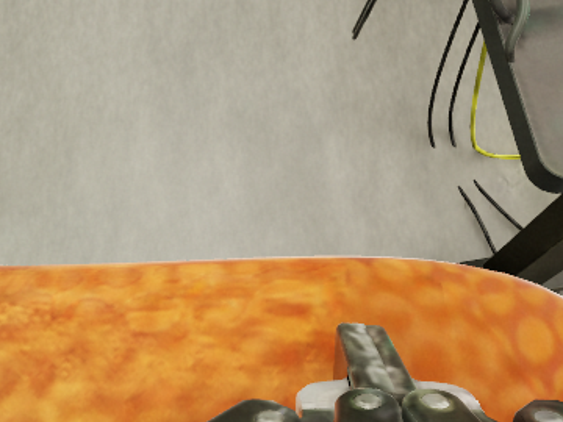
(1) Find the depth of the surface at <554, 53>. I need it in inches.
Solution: approximately 17.2 in
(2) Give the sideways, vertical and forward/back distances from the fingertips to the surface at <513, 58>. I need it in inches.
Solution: right 5.7 in, up 2.5 in and forward 11.8 in
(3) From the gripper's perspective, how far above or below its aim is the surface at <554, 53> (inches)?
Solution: up 2.6 in
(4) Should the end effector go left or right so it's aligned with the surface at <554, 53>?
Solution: right
